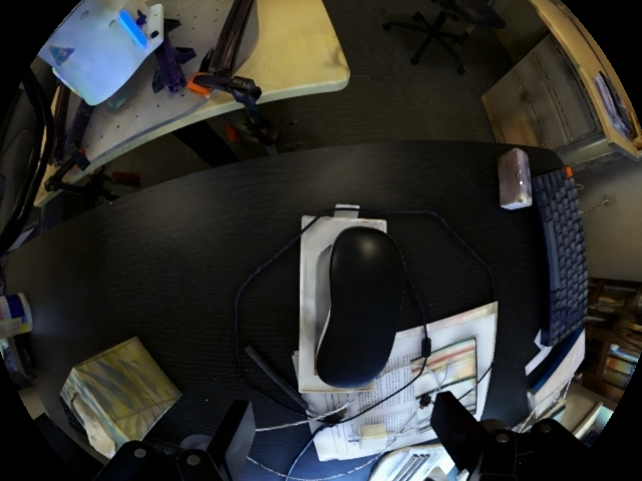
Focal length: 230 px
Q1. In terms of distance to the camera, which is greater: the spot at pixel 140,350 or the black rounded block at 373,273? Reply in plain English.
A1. Of the spot at pixel 140,350 and the black rounded block at 373,273, the camera is farther from the spot at pixel 140,350.

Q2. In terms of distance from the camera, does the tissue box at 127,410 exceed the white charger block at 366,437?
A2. no

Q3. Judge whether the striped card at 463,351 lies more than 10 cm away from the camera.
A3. yes

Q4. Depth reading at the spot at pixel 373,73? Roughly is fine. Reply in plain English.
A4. The distance from the camera to the spot at pixel 373,73 is 102 cm.

